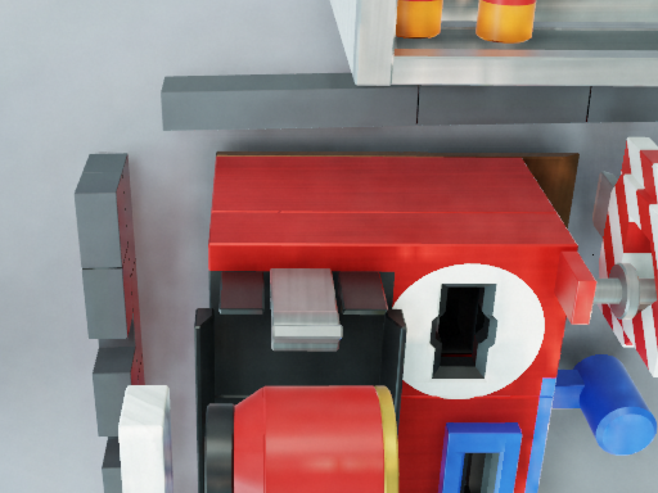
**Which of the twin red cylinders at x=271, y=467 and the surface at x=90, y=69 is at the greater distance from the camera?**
the surface at x=90, y=69

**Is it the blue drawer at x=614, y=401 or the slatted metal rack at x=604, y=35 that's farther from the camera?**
the blue drawer

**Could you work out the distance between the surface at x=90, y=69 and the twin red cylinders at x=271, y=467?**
9.2 centimetres

